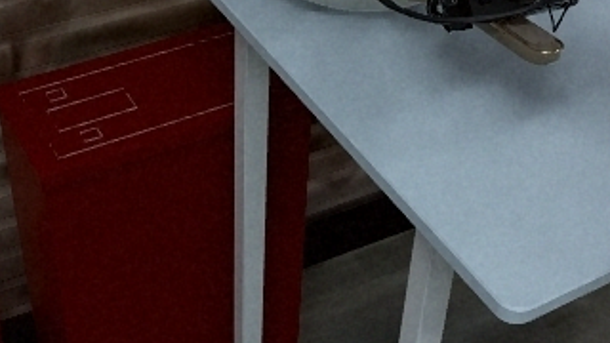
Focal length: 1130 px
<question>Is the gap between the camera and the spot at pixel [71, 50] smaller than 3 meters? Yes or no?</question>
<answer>Yes.</answer>
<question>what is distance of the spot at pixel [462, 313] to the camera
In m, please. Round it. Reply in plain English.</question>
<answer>1.8 meters.</answer>
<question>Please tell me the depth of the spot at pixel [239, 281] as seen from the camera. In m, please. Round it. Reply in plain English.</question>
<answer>The depth is 1.4 meters.</answer>
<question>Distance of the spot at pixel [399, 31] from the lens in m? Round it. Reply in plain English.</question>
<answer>1.1 meters.</answer>
